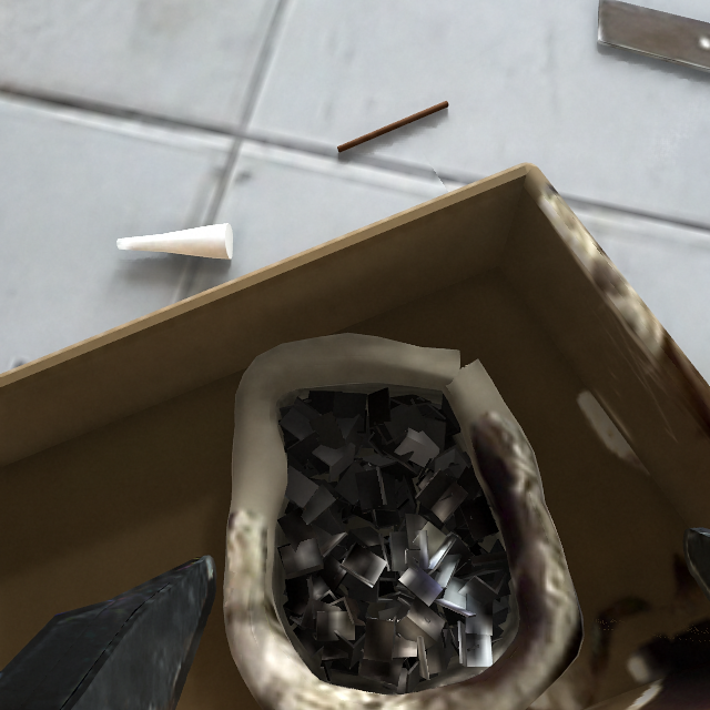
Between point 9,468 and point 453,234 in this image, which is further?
point 9,468

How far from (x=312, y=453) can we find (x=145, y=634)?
96 mm

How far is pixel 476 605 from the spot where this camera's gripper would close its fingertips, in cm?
5.8

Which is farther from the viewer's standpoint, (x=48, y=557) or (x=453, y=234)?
(x=48, y=557)

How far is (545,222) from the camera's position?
176 mm

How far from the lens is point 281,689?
163 mm

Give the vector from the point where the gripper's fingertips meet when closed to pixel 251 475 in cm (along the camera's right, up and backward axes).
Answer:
(-4.3, 0.5, -4.5)

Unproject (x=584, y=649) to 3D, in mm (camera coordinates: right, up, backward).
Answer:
(66, -84, -200)

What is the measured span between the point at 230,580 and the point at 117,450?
0.075 m

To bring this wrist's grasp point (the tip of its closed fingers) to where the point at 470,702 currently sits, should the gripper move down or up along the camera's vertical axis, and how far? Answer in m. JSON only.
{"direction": "down", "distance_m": 0.043}

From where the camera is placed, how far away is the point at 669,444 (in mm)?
183

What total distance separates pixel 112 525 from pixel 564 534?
0.139 metres

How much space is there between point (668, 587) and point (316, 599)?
4.05 inches

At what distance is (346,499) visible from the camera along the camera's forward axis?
0.199 m

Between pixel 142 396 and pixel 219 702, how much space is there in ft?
0.307

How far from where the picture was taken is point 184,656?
10.9 cm

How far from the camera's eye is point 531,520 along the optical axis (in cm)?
16.7

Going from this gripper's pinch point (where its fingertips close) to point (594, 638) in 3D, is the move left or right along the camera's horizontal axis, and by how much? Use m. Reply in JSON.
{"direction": "right", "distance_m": 0.052}

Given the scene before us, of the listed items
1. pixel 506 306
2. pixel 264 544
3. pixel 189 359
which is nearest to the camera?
pixel 264 544

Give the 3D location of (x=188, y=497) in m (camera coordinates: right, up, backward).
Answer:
(-0.053, -0.045, -0.220)

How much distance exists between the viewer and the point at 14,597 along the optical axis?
0.218 metres

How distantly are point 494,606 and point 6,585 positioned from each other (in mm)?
150

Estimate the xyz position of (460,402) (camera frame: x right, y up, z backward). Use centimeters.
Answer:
(2.7, -1.2, -17.6)

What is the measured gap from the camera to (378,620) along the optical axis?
0.579 feet

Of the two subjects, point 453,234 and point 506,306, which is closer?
point 453,234

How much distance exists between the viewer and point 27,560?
220mm

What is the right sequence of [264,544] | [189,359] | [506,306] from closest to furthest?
[264,544] < [189,359] < [506,306]
